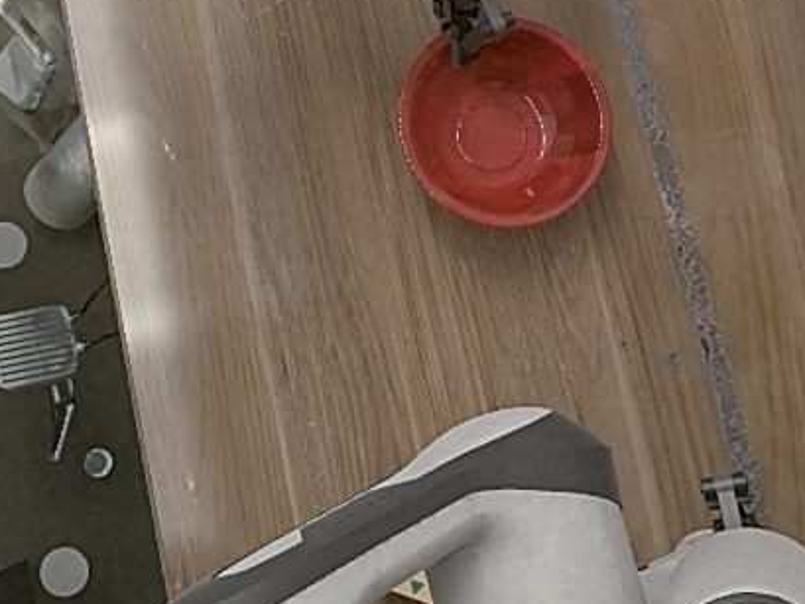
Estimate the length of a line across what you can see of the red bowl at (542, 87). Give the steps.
Actual span: about 16.5 cm
Edge pixels: (399, 143), (610, 107)
Apparent span = sqrt((610 - 399)^2 + (143 - 107)^2) = 214 px
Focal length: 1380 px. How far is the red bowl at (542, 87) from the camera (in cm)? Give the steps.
Depth = focal length * actual span / apparent span = 1380 * 16.5 / 214 = 106.4 cm
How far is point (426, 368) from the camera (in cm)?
112.4
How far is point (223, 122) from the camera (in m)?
1.143
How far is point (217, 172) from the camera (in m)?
1.137
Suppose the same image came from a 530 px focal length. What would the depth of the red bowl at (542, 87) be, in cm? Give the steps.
Depth = focal length * actual span / apparent span = 530 * 16.5 / 214 = 40.9 cm
